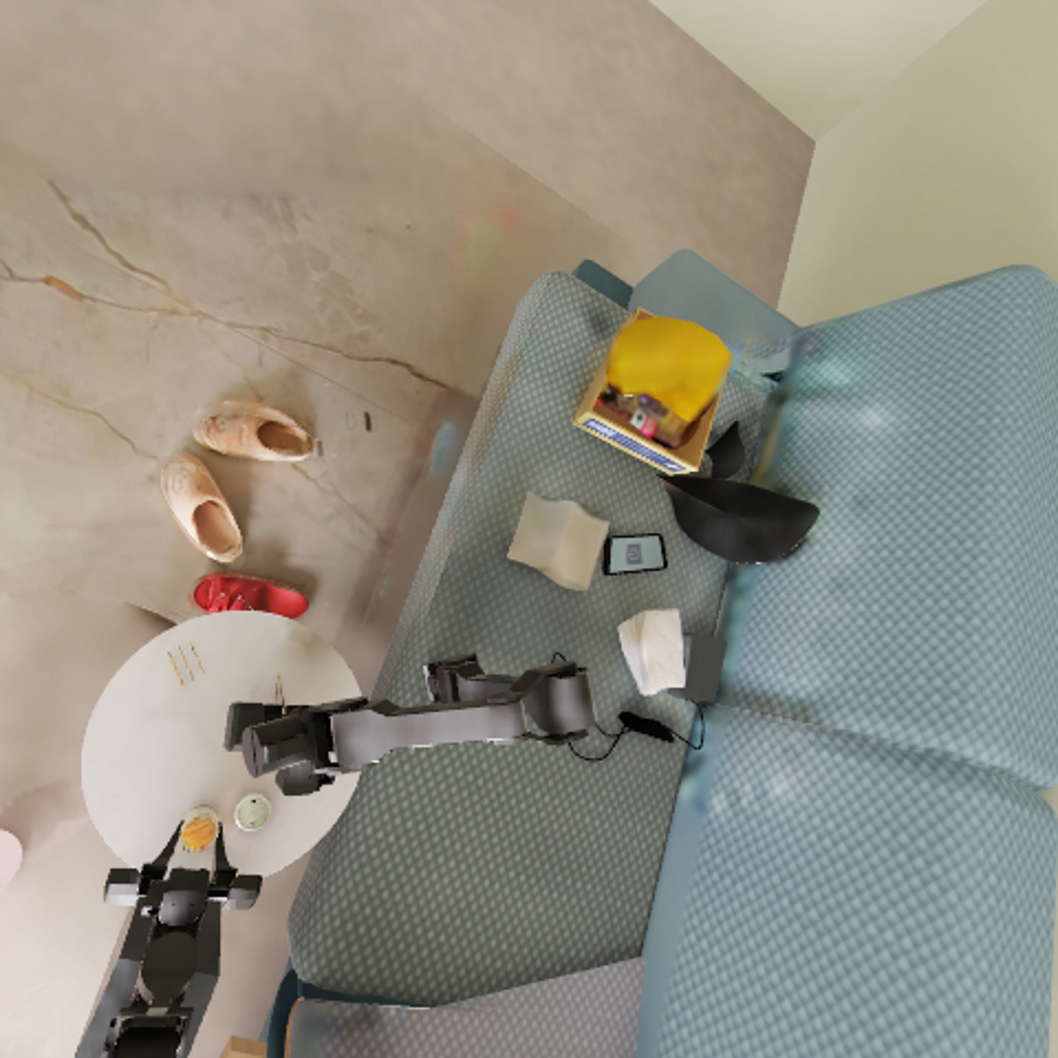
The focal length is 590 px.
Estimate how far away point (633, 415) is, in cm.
120.2
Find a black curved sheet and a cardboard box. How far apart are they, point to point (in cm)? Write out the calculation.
Black curved sheet: pixel (719, 516), depth ≈ 124.7 cm
Cardboard box: pixel (662, 358), depth ≈ 122.3 cm
Difference across the image ≈ 35.2 cm
Depth difference = 124.7 - 122.3 = 2.4 cm
Total distance = sqrt(difference across the image^2 + depth difference^2) = sqrt(35.2^2 + 2.4^2) = 35.3 cm
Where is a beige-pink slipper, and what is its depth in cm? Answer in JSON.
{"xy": [274, 441], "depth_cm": 139.7}
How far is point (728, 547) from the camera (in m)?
1.24
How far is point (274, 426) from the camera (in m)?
1.39
